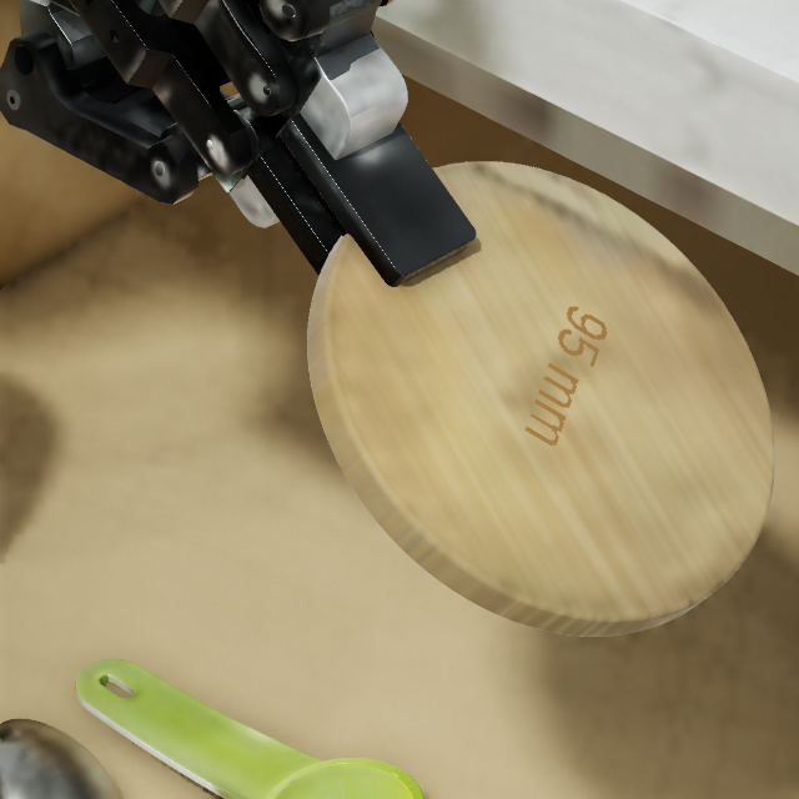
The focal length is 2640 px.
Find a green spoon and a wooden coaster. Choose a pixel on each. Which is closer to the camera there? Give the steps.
Green spoon: at (195, 750), depth: about 66.9 cm
Wooden coaster: at (576, 487), depth: about 48.2 cm
Compare the depths: 48.2 < 66.9
Answer: wooden coaster
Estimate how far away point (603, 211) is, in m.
0.519
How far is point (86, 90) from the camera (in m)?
0.556
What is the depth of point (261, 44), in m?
0.482
